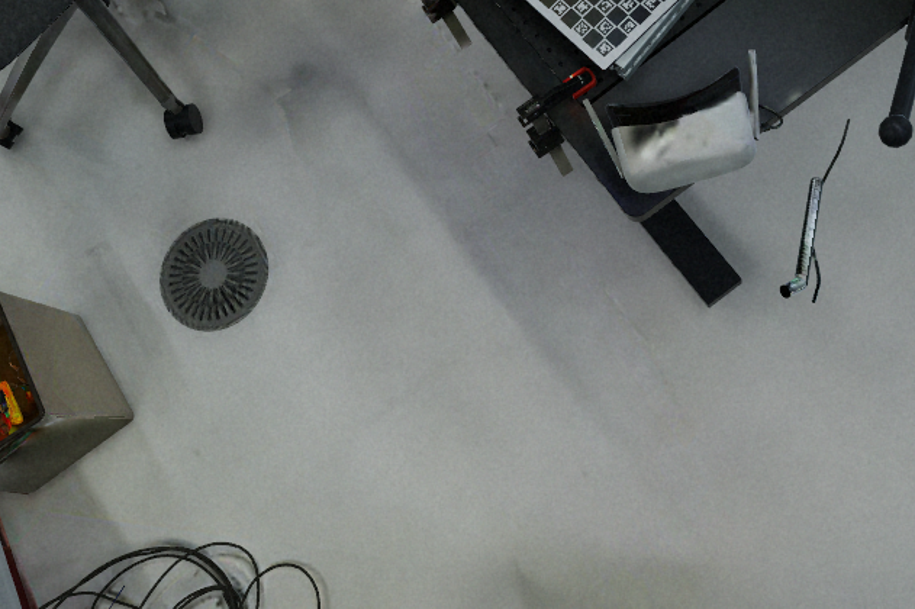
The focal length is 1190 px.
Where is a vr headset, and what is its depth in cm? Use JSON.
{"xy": [725, 121], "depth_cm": 135.0}
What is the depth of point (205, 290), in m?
2.355
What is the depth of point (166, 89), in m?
2.376
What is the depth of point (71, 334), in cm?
232.0
